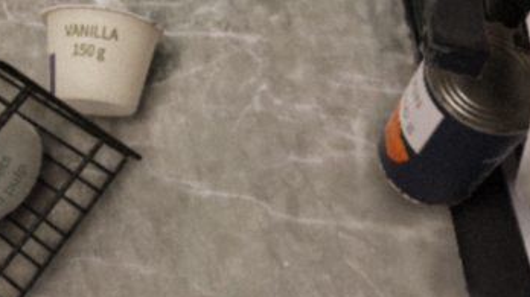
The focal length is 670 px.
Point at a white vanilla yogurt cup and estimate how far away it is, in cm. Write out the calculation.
Pixel: (113, 64)
Endpoints: (49, 60), (150, 60)
Size in the image = 150 - 49 = 101 px
Actual size: about 7.4 cm
Depth = focal length * actual size / size in the image = 670 * 7.4 / 101 = 49.1 cm
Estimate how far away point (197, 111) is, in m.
0.533
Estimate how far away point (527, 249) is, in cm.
41.9
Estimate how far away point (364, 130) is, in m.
0.488
